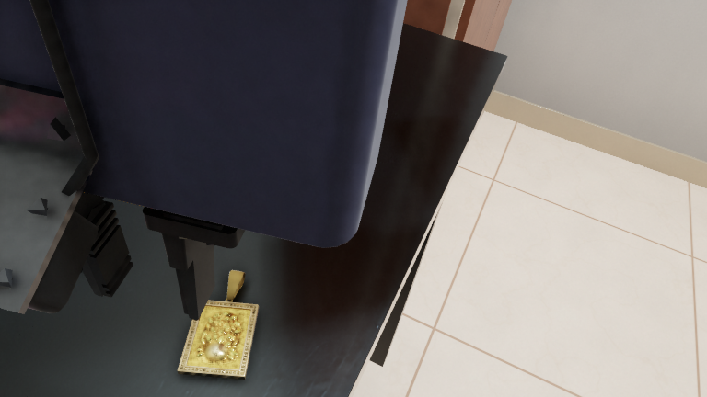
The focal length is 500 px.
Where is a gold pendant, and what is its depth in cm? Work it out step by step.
Position in the image: (219, 347)
Edges: (211, 376), (231, 270)
Span in pixels = sqrt((231 - 211)**2 + (376 - 270)**2) = 108 px
Actual span ~ 6.8 cm
Distance from the camera = focal length * actual span / span in pixels = 500 * 6.8 / 108 = 31.5 cm
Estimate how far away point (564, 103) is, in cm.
171.1
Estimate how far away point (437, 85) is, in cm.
53.4
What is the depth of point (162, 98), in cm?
9.8
